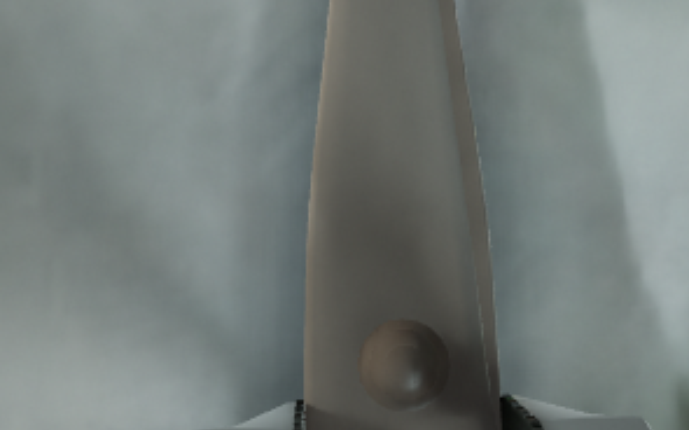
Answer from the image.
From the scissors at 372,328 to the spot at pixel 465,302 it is 0.013 m.
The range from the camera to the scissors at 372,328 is 0.226 m.
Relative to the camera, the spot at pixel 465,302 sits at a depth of 0.227 m.
